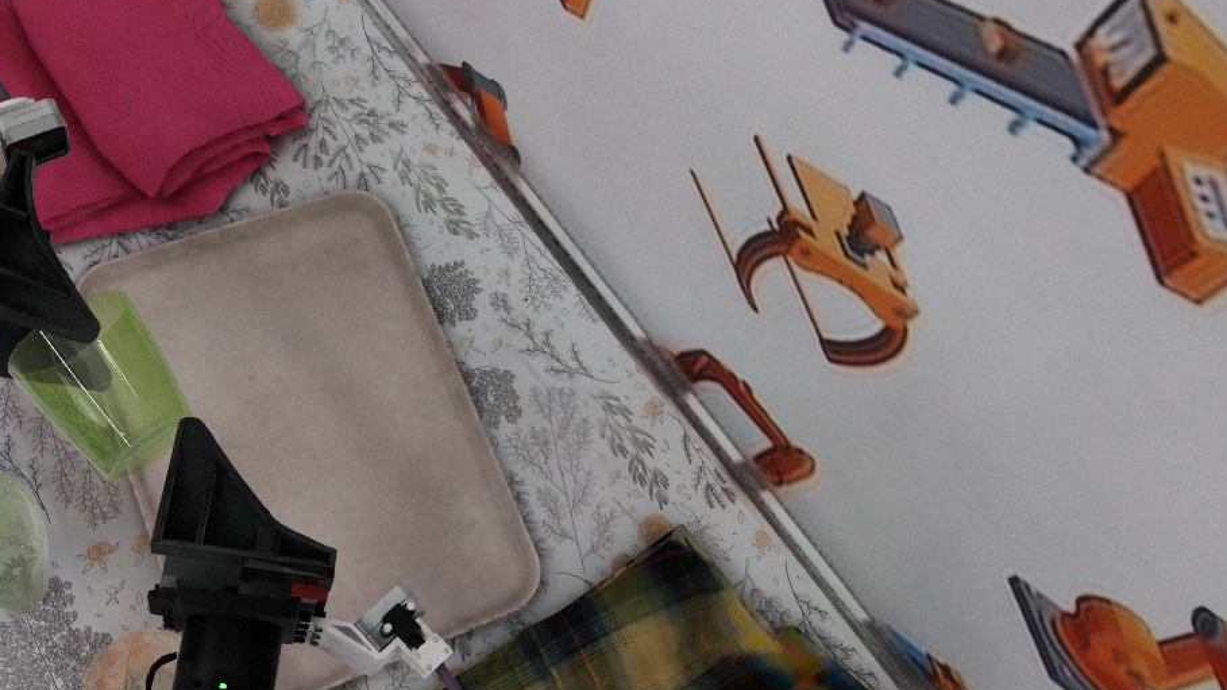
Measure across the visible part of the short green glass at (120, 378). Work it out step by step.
Actual size ≈ 7.5 cm
Edge pixels: (52, 422), (163, 352)
Size in pixels = √((163 − 52)² + (422 − 352)²) = 131 px
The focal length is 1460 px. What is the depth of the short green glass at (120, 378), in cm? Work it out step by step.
Distance from the camera = focal length × actual size / size in pixels = 1460 × 7.5 / 131 = 83.6 cm
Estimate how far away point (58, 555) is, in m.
1.090
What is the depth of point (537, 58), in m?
1.183
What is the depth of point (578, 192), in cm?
124.7
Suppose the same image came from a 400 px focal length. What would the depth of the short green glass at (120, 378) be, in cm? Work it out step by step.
Distance from the camera = focal length × actual size / size in pixels = 400 × 7.5 / 131 = 22.9 cm
